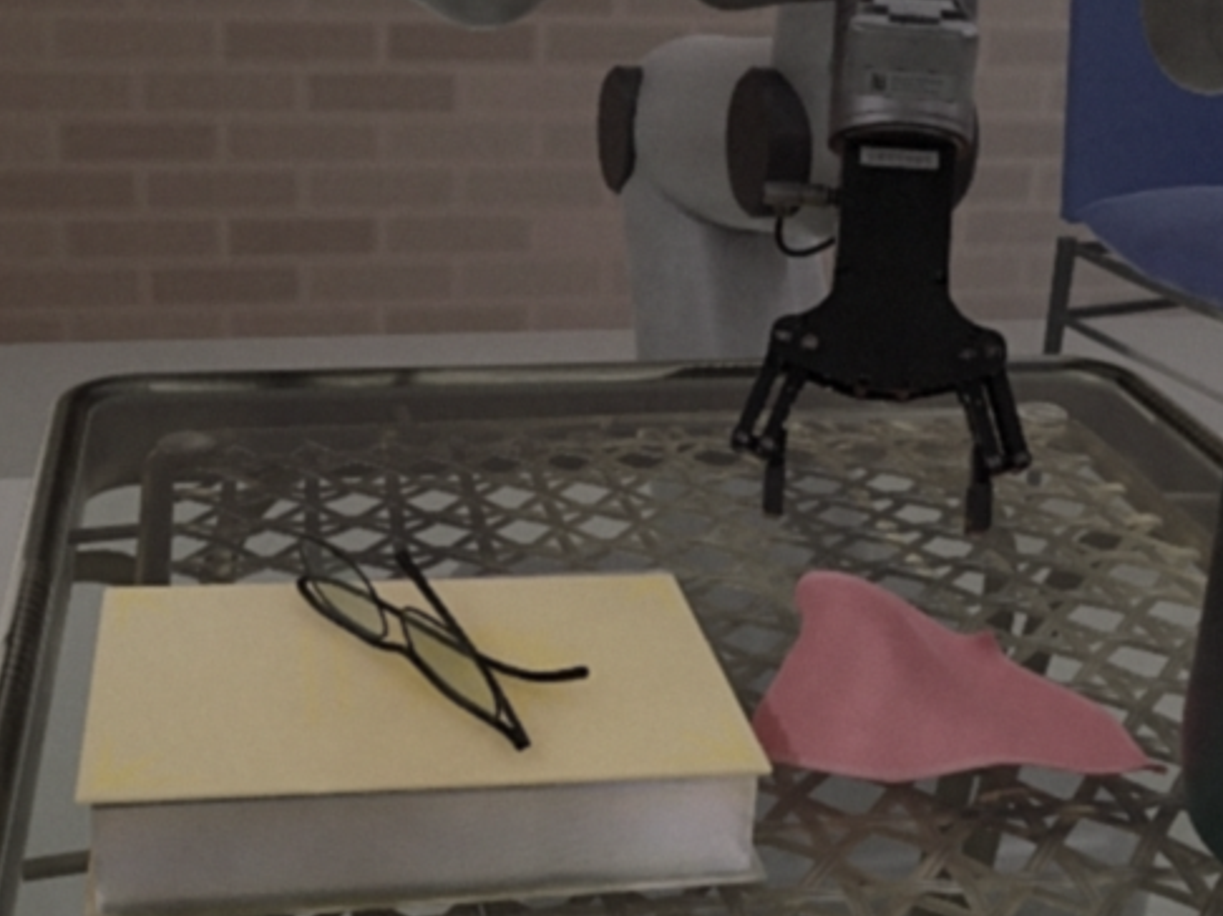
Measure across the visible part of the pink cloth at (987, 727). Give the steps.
Real span: about 13.2 cm
Edges: (785, 660), (1122, 772)
Span in the image = sqrt((1122 - 785)^2 + (772 - 660)^2) = 355 px
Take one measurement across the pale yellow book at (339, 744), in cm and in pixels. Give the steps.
Real span: about 22.4 cm
Edges: (80, 760), (746, 720)
Span in the image = sqrt((746 - 80)^2 + (760 - 720)^2) = 667 px
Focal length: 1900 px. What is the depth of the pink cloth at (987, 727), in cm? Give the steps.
Distance = focal length * real span / span in the image = 1900 * 13.2 / 355 = 70.6 cm
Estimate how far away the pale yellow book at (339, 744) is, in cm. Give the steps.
Distance = focal length * real span / span in the image = 1900 * 22.4 / 667 = 63.8 cm
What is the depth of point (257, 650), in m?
0.691
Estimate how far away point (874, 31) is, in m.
0.613
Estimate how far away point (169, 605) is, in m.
0.722
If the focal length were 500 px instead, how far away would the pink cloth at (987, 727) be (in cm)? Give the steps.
Distance = focal length * real span / span in the image = 500 * 13.2 / 355 = 18.6 cm
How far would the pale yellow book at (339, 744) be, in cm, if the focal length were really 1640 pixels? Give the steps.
Distance = focal length * real span / span in the image = 1640 * 22.4 / 667 = 55.1 cm
